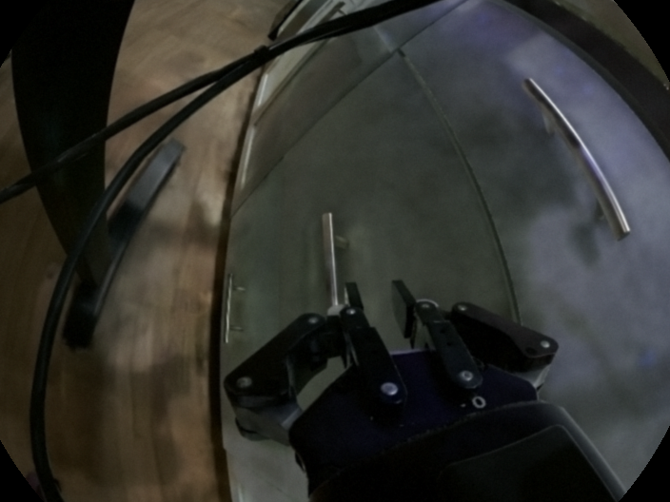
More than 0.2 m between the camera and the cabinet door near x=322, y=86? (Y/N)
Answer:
Y
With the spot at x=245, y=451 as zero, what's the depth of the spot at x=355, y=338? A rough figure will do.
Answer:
Depth difference is -0.27 m.
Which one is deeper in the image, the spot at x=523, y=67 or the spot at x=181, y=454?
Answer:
That's the spot at x=181, y=454.
